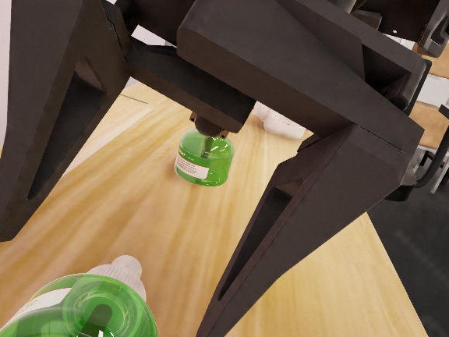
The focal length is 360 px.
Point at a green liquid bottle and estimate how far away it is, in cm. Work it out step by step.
Location: (215, 157)
Edge pixels: (177, 151), (230, 166)
Size in pixels = √((230 − 177)² + (166 − 151)²) = 55 px
Physical size ≈ 4.5 cm
Depth = focal length × physical size / size in pixels = 360 × 4.5 / 55 = 29.5 cm
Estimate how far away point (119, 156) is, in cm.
30.6
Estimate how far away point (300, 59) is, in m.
0.097
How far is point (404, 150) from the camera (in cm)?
9.4
